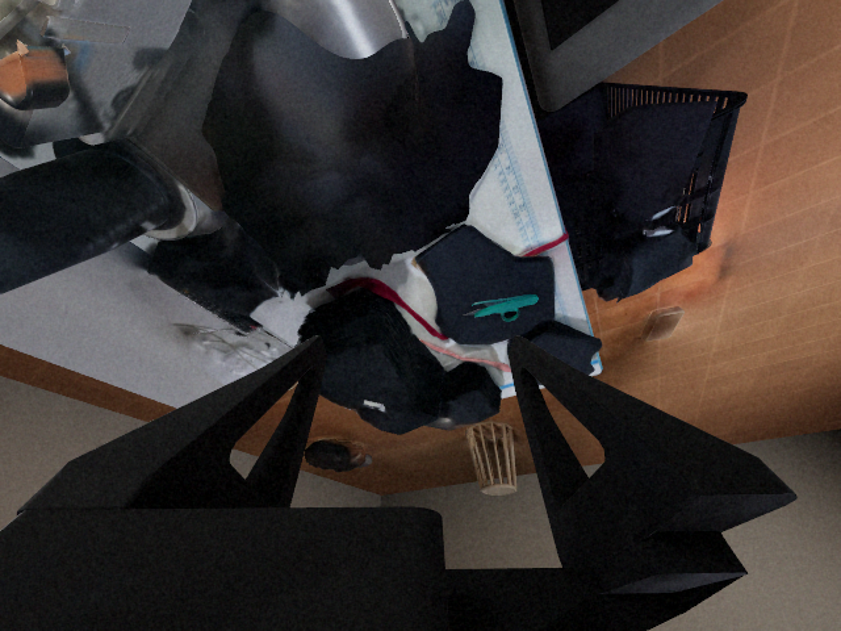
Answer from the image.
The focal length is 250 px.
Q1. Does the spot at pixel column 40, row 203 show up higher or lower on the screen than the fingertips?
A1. higher

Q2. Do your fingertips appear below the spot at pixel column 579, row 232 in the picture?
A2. yes

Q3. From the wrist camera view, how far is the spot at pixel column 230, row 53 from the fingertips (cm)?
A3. 21.7

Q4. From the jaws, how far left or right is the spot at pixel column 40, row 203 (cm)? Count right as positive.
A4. -27.4

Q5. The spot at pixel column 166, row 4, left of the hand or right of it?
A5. left

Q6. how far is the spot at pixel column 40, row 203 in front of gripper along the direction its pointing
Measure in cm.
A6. 11.1

